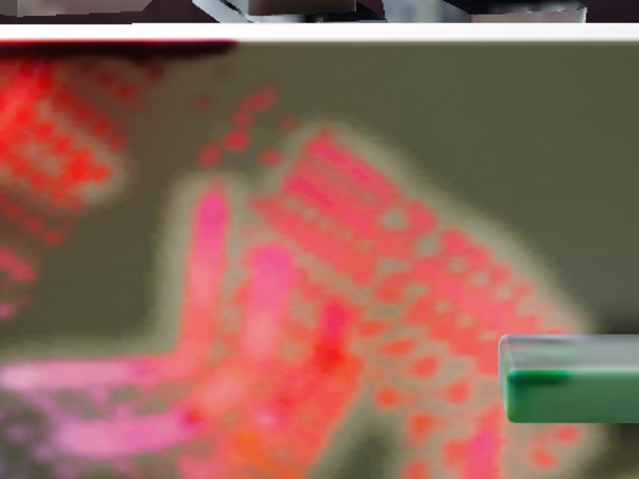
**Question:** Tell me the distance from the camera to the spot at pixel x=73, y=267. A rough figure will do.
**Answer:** 44 centimetres

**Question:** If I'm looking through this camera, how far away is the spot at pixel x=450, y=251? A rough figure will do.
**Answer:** 44 centimetres

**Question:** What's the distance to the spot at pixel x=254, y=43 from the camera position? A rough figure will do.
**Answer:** 43 centimetres

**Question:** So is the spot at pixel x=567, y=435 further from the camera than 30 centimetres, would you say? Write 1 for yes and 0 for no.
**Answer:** 1

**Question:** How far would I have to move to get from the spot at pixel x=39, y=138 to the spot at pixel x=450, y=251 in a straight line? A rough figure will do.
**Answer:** 8 centimetres

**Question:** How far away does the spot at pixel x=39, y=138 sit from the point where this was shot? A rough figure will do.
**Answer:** 43 centimetres

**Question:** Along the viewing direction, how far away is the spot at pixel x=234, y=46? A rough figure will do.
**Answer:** 43 centimetres

